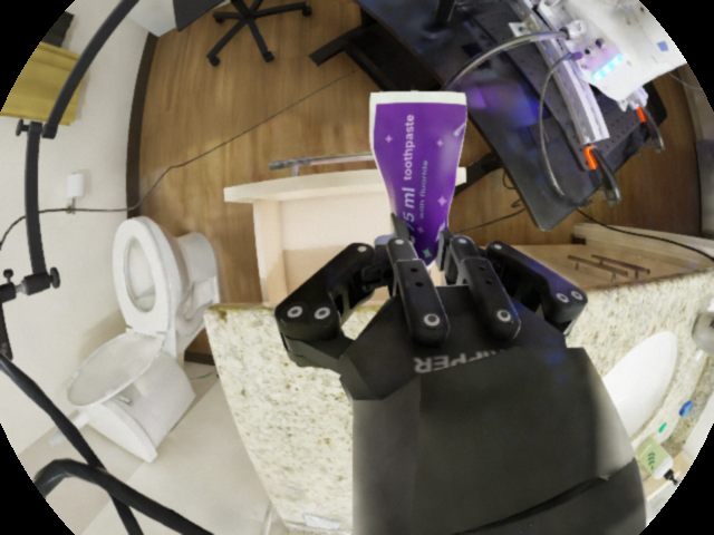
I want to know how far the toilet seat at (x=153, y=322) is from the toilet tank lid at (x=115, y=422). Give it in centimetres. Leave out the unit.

42

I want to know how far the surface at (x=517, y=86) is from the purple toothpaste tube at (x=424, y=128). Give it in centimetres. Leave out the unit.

37

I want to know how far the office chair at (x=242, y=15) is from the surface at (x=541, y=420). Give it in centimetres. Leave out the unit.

154

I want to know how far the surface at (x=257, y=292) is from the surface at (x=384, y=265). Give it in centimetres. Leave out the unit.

116

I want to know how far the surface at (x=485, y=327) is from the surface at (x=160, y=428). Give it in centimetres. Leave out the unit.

95

